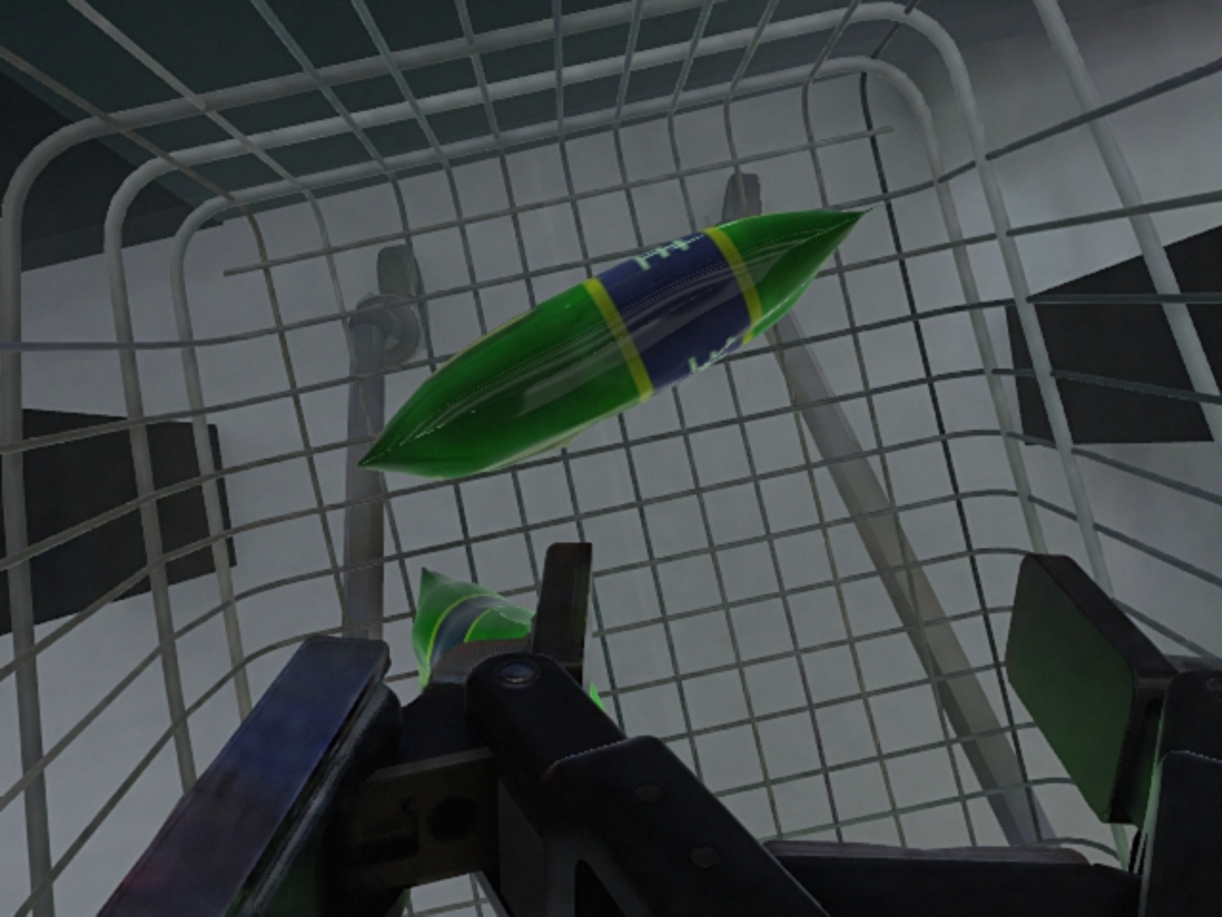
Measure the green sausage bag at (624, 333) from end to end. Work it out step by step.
Actual size ~ 16.5 cm
Endpoints: (382, 471), (841, 211)
Size in pixels = sqrt((841 - 382)**2 + (471 - 211)**2) = 528 px
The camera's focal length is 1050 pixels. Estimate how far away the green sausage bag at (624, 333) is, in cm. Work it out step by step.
Depth = focal length * actual size / size in pixels = 1050 * 16.5 / 528 = 32.8 cm
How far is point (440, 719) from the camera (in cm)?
11.8
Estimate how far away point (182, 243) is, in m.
0.40
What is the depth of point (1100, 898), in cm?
8.9
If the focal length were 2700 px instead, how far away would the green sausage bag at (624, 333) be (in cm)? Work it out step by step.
Depth = focal length * actual size / size in pixels = 2700 * 16.5 / 528 = 84.4 cm
